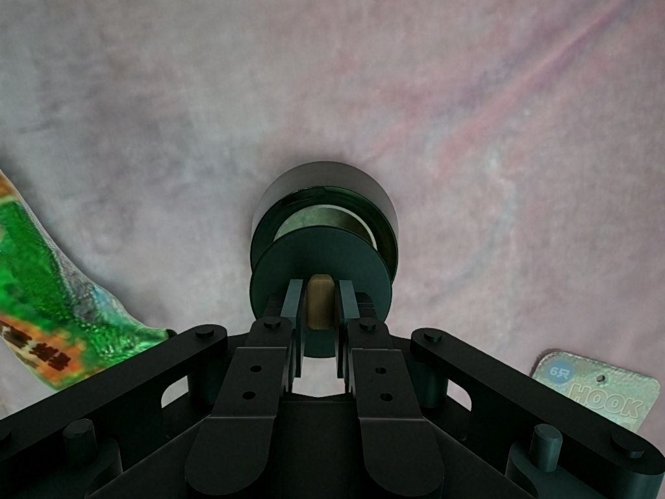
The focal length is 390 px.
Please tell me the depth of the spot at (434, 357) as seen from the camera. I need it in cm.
10
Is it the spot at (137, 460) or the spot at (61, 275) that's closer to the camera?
spot at (137, 460)
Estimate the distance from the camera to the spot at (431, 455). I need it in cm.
6
